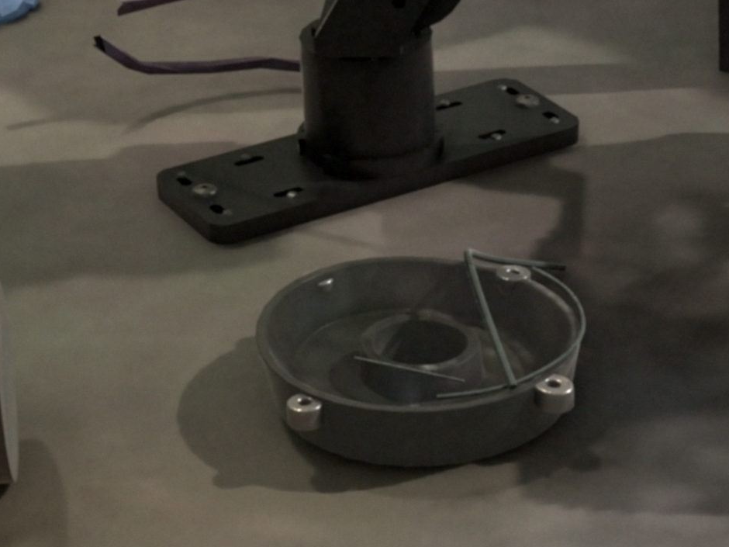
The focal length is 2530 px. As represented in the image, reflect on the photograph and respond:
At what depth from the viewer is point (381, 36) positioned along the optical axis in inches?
44.57

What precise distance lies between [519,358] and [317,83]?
8.03 inches

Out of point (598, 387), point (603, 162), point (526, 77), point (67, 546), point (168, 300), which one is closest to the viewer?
point (67, 546)

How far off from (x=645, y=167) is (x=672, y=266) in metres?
0.100

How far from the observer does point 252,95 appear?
1289mm

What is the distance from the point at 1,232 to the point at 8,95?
156mm

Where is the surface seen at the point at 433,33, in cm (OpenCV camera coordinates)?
(3.7, -12.8, 135.0)

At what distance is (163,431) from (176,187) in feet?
0.657

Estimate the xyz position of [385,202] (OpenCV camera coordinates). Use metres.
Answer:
(0.010, -0.033, 1.174)

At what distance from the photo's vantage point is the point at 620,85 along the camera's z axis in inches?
50.35

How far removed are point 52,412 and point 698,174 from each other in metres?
0.342

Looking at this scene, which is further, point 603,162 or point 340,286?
point 603,162

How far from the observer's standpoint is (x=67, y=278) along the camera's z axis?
1.121 m

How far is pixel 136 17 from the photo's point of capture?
1389 millimetres

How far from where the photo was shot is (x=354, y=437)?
965mm

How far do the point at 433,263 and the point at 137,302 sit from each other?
134 mm

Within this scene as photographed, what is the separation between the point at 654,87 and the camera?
127.5cm

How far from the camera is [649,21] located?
53.21 inches

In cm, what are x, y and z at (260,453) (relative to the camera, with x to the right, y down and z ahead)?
(-4.0, 7.0, 98.5)

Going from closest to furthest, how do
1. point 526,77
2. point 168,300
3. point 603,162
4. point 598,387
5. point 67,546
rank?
point 67,546, point 598,387, point 168,300, point 603,162, point 526,77

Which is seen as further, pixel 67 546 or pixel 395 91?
pixel 395 91

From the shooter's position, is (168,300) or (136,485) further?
(168,300)

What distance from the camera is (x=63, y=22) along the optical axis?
4.554 ft
